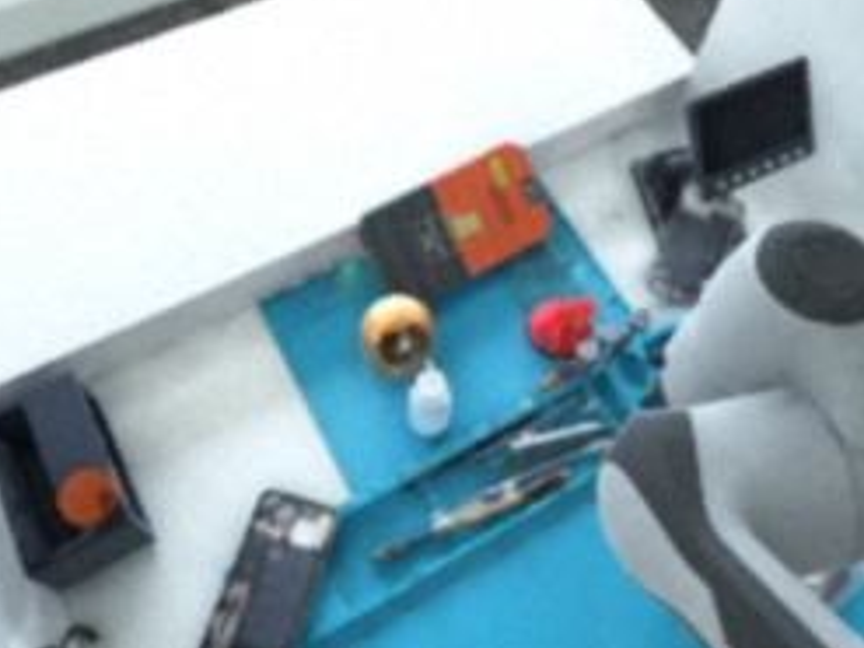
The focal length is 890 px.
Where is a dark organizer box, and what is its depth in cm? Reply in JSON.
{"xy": [26, 432], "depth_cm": 77.2}
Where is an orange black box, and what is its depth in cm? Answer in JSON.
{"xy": [397, 236], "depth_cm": 85.5}
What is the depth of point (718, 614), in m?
0.39
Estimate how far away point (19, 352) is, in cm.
76.9
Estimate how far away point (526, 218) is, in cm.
90.9
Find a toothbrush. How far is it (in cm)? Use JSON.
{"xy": [543, 488], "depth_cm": 78.8}
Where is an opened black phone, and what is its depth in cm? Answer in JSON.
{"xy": [267, 625], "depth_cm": 71.2}
